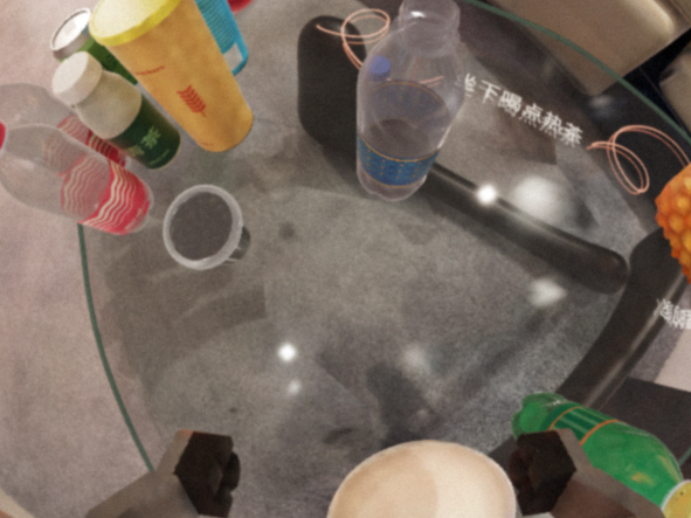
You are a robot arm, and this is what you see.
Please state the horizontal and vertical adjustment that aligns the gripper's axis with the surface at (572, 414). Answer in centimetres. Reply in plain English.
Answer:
Aligning the claw with the surface at (572, 414) in the tool frame takes 15.9 cm to the right and 11.1 cm down.
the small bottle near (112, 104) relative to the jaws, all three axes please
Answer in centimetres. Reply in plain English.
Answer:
I'd say 20.6 cm to the left, 12.8 cm up and 19.1 cm forward.
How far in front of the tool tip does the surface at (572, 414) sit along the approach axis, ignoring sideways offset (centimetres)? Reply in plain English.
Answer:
Looks like 12.2 cm.
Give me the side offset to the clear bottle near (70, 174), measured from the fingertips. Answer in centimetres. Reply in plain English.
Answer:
Just about 22.1 cm to the left.
